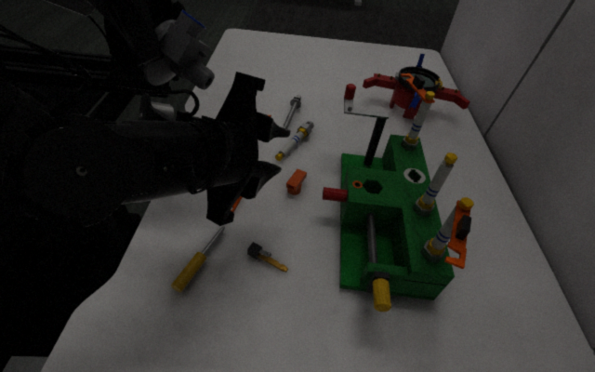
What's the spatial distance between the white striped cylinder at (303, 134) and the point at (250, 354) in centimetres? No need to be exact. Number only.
37
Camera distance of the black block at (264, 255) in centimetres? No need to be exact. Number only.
42
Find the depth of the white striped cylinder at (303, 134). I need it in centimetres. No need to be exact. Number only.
59
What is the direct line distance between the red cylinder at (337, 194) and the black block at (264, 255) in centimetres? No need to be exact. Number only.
12
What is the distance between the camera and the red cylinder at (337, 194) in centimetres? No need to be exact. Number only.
44
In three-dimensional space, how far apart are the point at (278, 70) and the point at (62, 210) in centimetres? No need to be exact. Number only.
68
